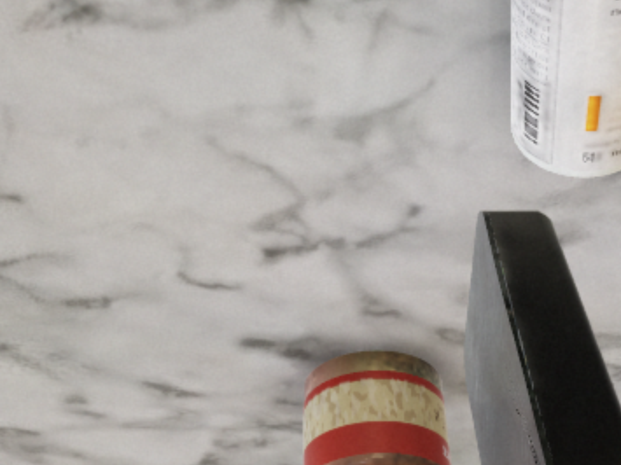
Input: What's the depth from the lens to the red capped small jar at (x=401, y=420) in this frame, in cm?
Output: 25.6 centimetres
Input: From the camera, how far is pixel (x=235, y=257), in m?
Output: 0.235 metres
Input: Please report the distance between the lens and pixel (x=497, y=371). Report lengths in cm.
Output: 7.7 centimetres
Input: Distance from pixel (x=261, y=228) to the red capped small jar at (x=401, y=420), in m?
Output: 0.074 metres
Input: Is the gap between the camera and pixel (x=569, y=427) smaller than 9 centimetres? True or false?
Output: true
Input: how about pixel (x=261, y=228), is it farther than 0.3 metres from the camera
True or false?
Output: false
